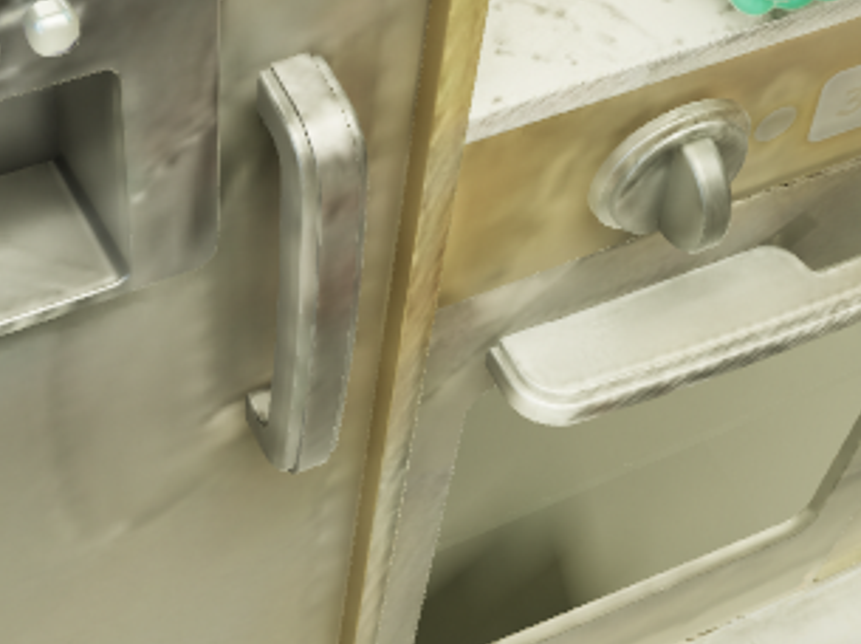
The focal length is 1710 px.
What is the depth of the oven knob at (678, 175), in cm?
53.0
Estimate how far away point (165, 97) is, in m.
0.409
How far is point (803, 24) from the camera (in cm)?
52.0
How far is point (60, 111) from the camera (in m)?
0.458
